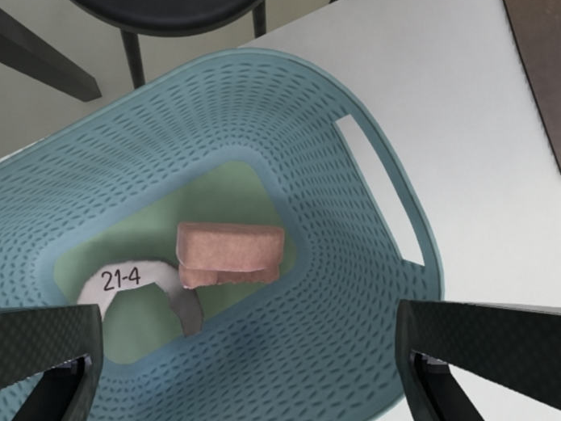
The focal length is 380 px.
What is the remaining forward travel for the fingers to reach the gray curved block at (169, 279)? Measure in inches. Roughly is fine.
About 4 in
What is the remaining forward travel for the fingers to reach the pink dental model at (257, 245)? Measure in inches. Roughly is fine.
About 3 in
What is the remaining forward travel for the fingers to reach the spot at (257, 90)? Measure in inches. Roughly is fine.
About 2 in
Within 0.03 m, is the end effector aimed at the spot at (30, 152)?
No
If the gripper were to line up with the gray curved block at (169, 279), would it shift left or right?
Left
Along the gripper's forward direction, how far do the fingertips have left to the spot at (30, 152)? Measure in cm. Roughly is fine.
About 2 cm
